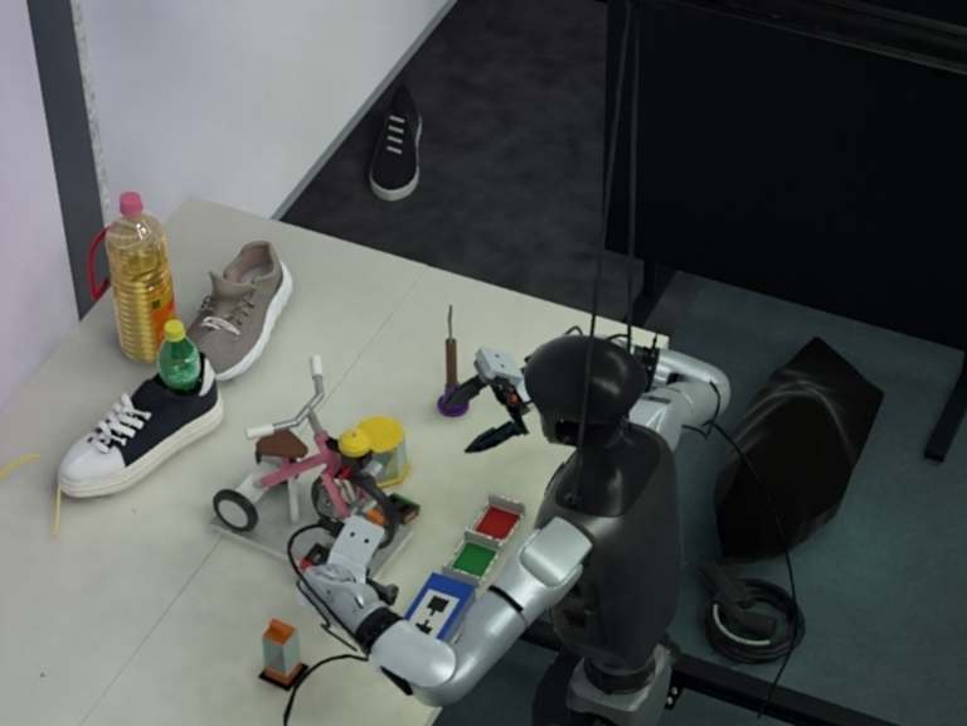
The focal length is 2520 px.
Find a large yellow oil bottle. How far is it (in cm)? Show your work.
Pixel: (149, 313)
Edge pixels: (90, 292), (172, 282)
Span in pixels = sqrt((172 - 90)**2 + (292 - 282)**2) = 83 px
Actual span ~ 11.9 cm
Depth = focal length * actual span / span in pixels = 2520 * 11.9 / 83 = 361.3 cm
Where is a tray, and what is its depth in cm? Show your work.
Pixel: (477, 566)
Edge pixels: (465, 528), (503, 551)
Span in pixels = sqrt((503 - 465)**2 + (551 - 528)**2) = 44 px
Actual span ~ 6.0 cm
Depth = focal length * actual span / span in pixels = 2520 * 6.0 / 44 = 343.6 cm
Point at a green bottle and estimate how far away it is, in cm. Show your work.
Pixel: (173, 366)
Edge pixels: (158, 370), (199, 365)
Span in pixels = sqrt((199 - 158)**2 + (370 - 365)**2) = 41 px
Actual span ~ 5.7 cm
Depth = focal length * actual span / span in pixels = 2520 * 5.7 / 41 = 350.3 cm
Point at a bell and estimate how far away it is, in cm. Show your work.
Pixel: (348, 445)
Edge pixels: (354, 428), (359, 475)
Span in pixels = sqrt((359 - 354)**2 + (475 - 428)**2) = 47 px
Actual span ~ 6.4 cm
Depth = focal length * actual span / span in pixels = 2520 * 6.4 / 47 = 343.1 cm
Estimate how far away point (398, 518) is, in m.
3.325
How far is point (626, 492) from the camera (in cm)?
303.8
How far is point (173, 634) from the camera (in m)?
3.307
